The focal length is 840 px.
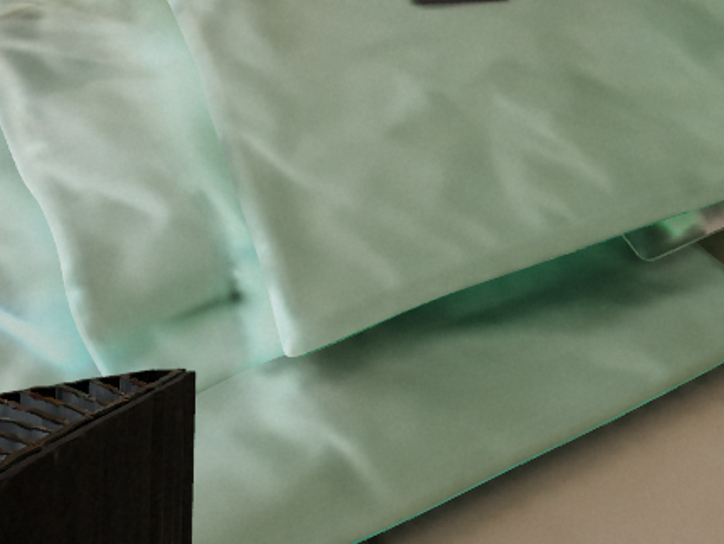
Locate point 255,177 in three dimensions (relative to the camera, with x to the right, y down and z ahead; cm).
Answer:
(-3.8, -3.5, 31.5)

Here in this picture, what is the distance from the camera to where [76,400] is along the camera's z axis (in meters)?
0.108

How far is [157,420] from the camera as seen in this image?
110 mm

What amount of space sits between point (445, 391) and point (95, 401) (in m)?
0.184

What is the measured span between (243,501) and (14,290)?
0.132 metres

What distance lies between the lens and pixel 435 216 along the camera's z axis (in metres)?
0.301

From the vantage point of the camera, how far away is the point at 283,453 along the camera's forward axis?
0.872 ft

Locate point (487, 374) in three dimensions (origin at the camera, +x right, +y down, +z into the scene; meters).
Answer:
(0.042, 0.033, 0.282)

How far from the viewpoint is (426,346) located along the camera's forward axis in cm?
29.0

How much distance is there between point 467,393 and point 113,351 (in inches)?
4.50

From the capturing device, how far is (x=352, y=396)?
276 mm

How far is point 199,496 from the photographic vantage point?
0.261 m

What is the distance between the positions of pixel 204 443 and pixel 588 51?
0.759 feet

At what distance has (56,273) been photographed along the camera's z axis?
1.104 feet

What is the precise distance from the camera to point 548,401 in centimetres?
27.5

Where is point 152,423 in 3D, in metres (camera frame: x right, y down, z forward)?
(-0.024, 0.017, 0.109)

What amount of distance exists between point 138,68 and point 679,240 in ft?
0.855
